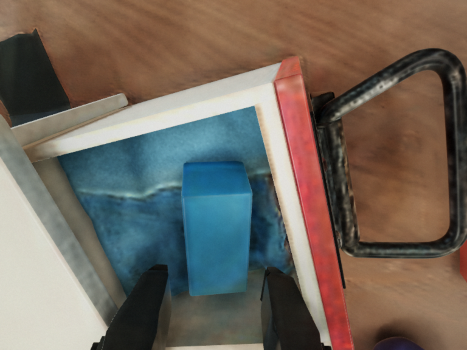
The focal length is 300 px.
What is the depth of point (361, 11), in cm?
15.0
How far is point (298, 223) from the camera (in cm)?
10.6
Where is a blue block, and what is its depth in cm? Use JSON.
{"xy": [211, 262], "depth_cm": 13.8}
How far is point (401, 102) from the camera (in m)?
0.16
